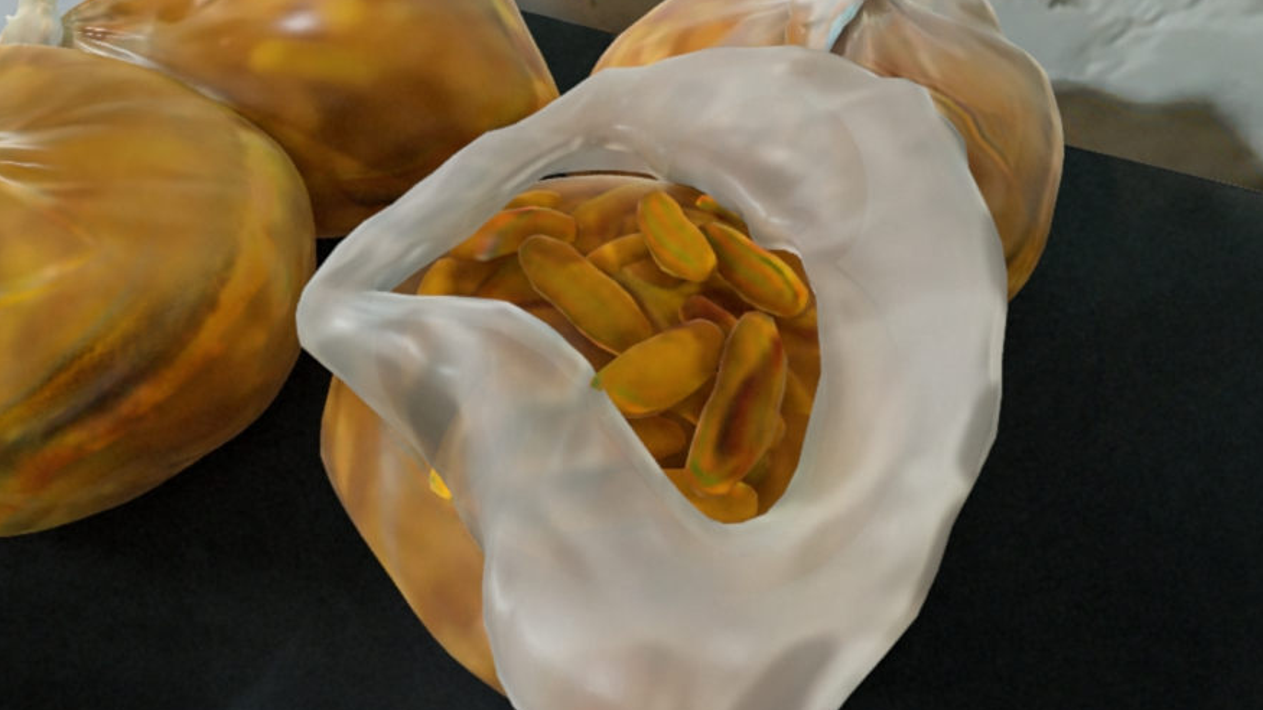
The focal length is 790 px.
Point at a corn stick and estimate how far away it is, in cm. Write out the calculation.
Location: (618, 321)
Edge pixels: (564, 315), (603, 273)
Span in the image = √((603 − 564)² + (315 − 273)²) = 57 px
True span ≈ 1.3 cm
Depth = focal length × true span / span in the image = 790 × 1.3 / 57 = 18.0 cm
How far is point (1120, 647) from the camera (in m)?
0.226
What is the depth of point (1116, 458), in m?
0.261
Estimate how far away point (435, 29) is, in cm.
26.4
